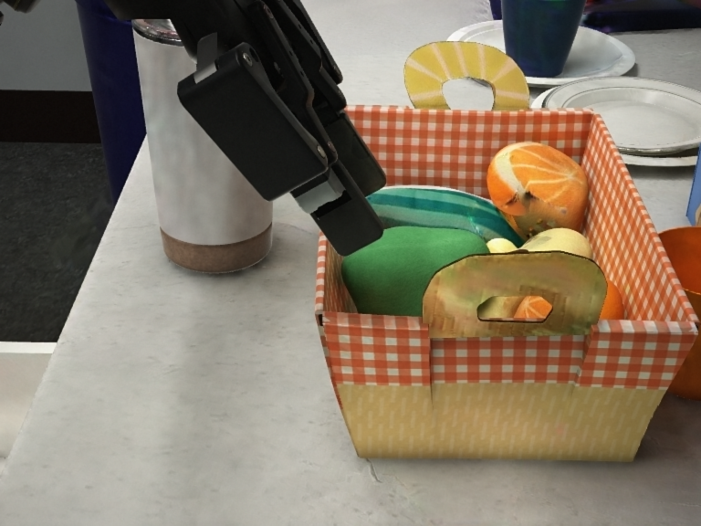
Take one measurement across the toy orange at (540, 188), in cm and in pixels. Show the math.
Real size: about 6.2 cm
Edges: (491, 197), (587, 180)
Size in pixels = sqrt((587 - 491)^2 + (197 - 180)^2) = 97 px
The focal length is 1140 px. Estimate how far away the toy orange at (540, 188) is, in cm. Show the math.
Depth = focal length * real size / size in pixels = 1140 * 6.2 / 97 = 72.9 cm
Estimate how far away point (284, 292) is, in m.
0.731
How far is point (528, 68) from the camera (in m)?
1.055
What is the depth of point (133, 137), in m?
2.406
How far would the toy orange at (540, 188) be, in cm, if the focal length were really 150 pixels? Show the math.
Depth = focal length * real size / size in pixels = 150 * 6.2 / 97 = 9.6 cm
